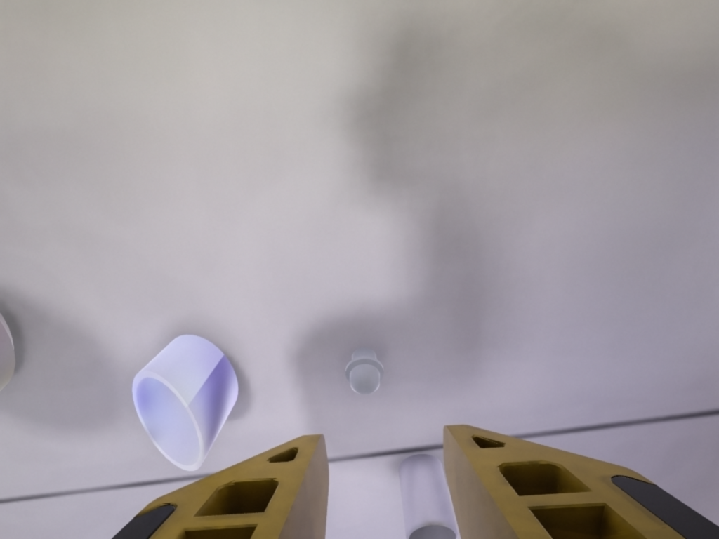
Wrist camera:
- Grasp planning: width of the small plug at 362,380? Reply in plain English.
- The breadth of the small plug at 362,380 is about 1.1 cm.
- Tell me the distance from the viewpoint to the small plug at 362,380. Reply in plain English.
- The z-distance from the camera to the small plug at 362,380 is 10.0 cm.
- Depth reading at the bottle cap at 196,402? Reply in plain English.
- The bottle cap at 196,402 sits 9.5 cm from the camera.
